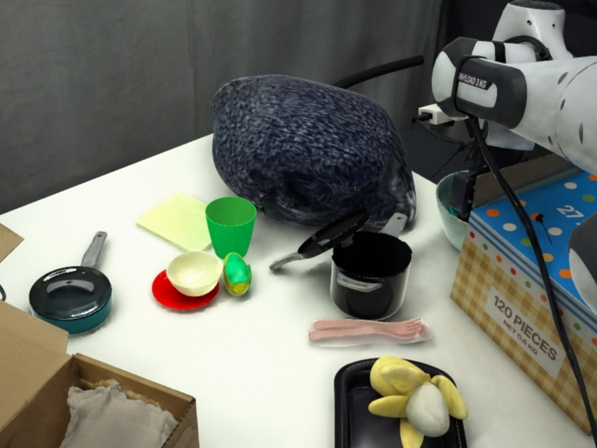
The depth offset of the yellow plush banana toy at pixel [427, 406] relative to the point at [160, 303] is -197 millimeters.
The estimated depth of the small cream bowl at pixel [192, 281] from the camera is 1075 millimeters.
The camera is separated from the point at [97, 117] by 1530 millimeters.
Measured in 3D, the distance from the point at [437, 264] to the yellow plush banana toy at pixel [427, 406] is 347 millimeters.
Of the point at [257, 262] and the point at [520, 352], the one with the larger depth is the point at [257, 262].
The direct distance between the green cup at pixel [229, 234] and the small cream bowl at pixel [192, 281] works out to 90 millimeters.
